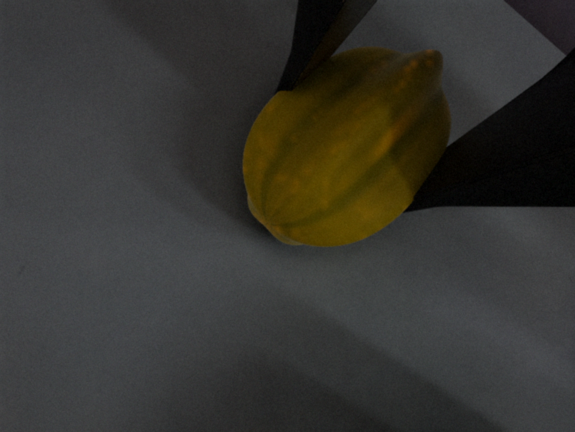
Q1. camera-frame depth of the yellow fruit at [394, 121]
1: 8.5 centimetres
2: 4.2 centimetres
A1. 1

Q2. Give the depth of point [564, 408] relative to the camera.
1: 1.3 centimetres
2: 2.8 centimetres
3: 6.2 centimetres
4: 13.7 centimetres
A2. 4

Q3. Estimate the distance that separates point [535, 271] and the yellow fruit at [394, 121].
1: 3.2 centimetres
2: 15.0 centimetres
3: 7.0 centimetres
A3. 2

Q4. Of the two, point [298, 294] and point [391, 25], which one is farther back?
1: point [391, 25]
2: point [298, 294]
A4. 1

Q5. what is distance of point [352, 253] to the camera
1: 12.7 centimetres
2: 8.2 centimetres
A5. 1

